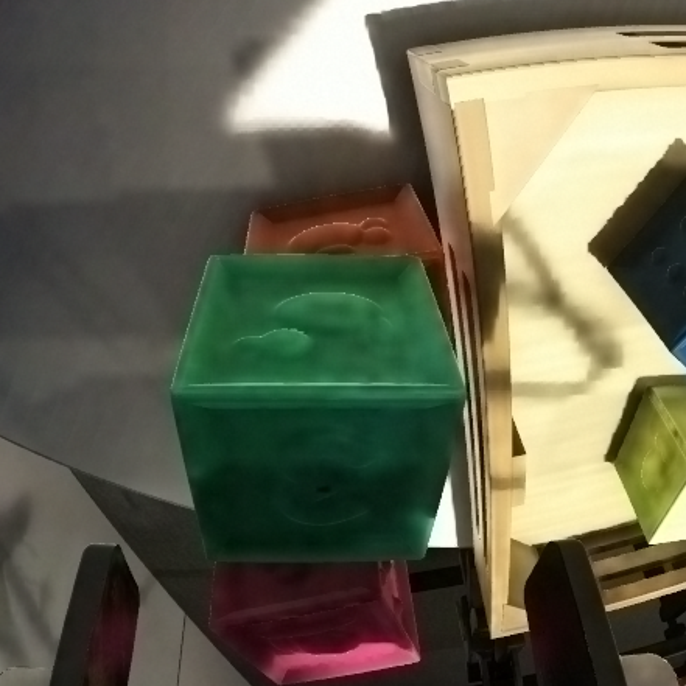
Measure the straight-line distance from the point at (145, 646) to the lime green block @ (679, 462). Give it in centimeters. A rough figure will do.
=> Approximately 159 cm.
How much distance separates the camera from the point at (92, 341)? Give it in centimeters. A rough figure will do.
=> It's 22 cm away.
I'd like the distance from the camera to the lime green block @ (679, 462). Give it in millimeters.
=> Looks like 216 mm.
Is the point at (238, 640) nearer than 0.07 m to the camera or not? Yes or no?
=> no
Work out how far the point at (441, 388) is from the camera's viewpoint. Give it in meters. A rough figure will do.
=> I'd estimate 0.10 m.
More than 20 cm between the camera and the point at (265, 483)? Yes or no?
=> no
